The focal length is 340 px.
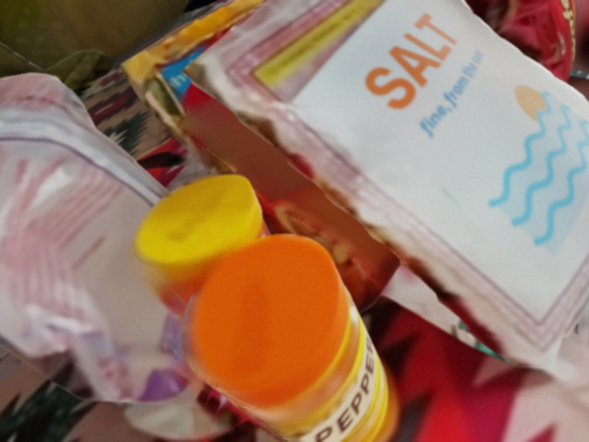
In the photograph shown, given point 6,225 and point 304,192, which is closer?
point 6,225

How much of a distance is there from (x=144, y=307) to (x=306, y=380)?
86 mm

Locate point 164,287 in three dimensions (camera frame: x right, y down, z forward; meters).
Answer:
(-0.060, 0.031, 0.157)

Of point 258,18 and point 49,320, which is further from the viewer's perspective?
point 258,18

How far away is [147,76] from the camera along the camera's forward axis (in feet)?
0.603

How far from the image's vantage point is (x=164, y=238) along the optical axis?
0.127 m

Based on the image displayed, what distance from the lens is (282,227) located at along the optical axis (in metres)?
0.177

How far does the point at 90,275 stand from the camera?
0.426 ft

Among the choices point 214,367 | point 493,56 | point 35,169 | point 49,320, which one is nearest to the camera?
point 214,367

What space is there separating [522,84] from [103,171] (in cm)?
20.0

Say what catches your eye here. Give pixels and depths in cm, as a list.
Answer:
- white salt packet [443,183]: 13.7 cm

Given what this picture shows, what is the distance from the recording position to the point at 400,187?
13.7 cm

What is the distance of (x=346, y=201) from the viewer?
0.140 metres

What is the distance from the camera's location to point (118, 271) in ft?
0.458

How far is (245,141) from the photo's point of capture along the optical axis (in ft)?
0.629

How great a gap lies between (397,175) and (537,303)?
0.072 metres

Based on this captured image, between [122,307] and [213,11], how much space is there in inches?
6.37

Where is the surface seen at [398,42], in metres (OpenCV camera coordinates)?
(0.047, -0.080, 0.155)
